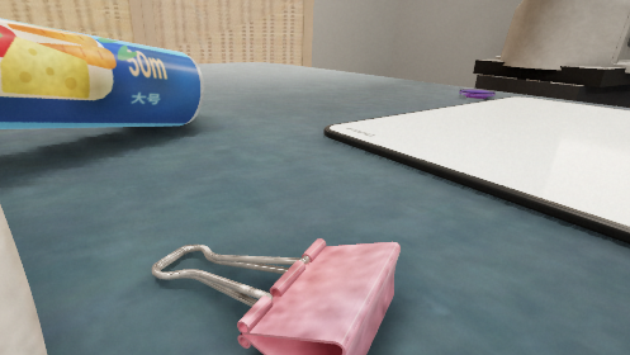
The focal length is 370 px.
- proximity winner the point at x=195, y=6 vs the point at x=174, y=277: The point at x=174, y=277
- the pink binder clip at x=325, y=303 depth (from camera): 63 millimeters
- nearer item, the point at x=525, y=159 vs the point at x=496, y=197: The point at x=496, y=197
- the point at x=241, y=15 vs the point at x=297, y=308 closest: The point at x=297, y=308
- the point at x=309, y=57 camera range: 1176 millimeters
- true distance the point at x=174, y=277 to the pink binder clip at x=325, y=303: 39 millimeters
